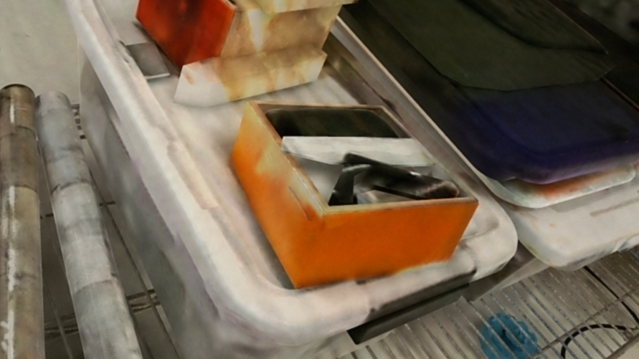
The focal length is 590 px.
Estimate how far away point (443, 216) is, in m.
0.407
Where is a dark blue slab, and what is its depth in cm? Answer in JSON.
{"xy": [516, 125], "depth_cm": 52.7}
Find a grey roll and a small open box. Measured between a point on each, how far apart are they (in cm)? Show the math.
Grey roll: at (87, 242), depth ≈ 50.2 cm
Small open box: at (342, 238), depth ≈ 37.2 cm
Offset across the image ≈ 20.8 cm
Depth offset = 50.2 − 37.2 = 13.0 cm
Straight-line distance = √(offset across the image² + depth offset²) = √(20.8² + 13.0²) = 24.5 cm
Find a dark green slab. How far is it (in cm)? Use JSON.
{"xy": [446, 36], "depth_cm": 61.0}
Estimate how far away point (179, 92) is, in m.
0.498
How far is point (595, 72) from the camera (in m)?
0.722
